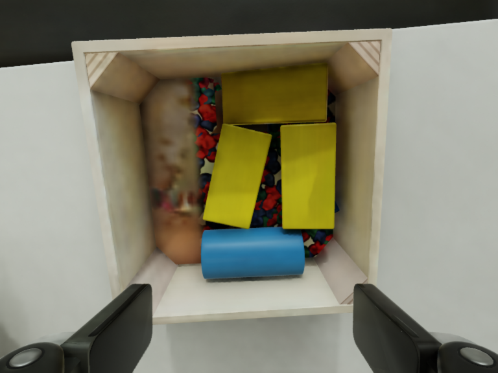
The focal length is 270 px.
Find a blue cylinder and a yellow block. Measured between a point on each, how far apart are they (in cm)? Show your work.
Blue cylinder: at (272, 241), depth ≈ 15.5 cm
Yellow block: at (311, 203), depth ≈ 15.0 cm
Difference in the image plane ≈ 3.2 cm
Depth difference = 15.5 − 15.0 = 0.5 cm
Straight-line distance = √(difference in the image plane² + depth difference²) = √(3.2² + 0.5²) = 3.2 cm
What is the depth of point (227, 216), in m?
0.163
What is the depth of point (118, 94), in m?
0.135
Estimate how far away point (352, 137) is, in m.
0.145
